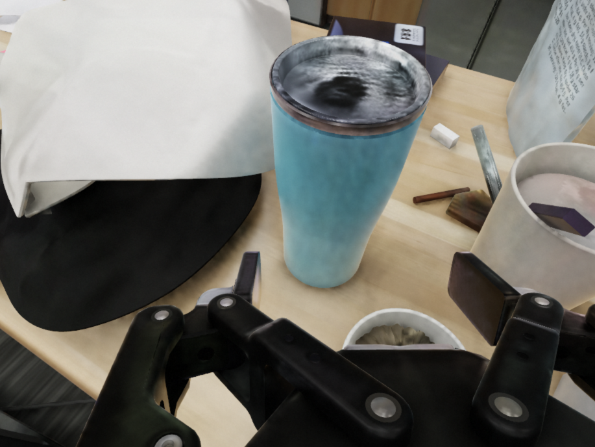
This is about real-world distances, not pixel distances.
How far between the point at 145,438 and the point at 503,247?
0.25 meters

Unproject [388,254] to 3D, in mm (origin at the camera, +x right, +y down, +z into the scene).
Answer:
(85, 29, 335)

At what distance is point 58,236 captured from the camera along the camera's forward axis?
25.5cm

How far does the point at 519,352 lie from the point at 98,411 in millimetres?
96

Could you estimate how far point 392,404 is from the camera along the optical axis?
70 millimetres

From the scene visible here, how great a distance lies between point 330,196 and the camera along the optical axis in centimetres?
20.4

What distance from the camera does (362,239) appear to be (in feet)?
0.84

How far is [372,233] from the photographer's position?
1.147 ft

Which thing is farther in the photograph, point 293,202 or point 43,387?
point 43,387

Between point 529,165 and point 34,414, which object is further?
point 34,414

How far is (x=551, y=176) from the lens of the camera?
10.24 inches

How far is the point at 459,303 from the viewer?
0.15 metres

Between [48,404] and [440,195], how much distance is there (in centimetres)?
132.7

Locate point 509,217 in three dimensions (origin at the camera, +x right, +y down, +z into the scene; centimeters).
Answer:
(13.8, -0.4, 23.3)

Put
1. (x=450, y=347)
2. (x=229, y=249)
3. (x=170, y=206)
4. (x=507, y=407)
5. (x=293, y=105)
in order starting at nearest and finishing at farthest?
(x=507, y=407) → (x=450, y=347) → (x=293, y=105) → (x=170, y=206) → (x=229, y=249)

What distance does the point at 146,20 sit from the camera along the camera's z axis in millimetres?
287

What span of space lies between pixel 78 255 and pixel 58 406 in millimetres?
1229
